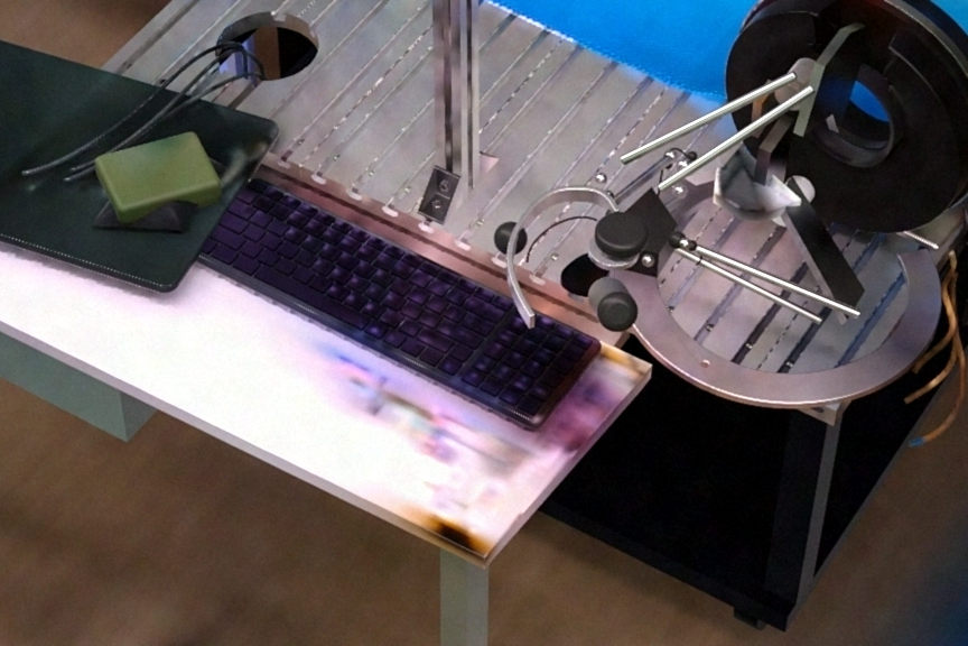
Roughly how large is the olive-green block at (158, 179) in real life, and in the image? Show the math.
Actual span: about 11.2 cm
Edge pixels: (98, 178), (220, 182)
Span in pixels = sqrt((220 - 98)^2 + (182 - 178)^2) = 122 px
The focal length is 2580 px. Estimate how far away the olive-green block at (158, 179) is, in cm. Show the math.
Depth = focal length * actual span / span in pixels = 2580 * 11.2 / 122 = 236.9 cm
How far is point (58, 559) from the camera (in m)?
3.04
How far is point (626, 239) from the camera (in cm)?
208.5
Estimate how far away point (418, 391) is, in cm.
225.6
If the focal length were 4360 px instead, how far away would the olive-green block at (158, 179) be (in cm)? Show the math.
Depth = focal length * actual span / span in pixels = 4360 * 11.2 / 122 = 400.3 cm
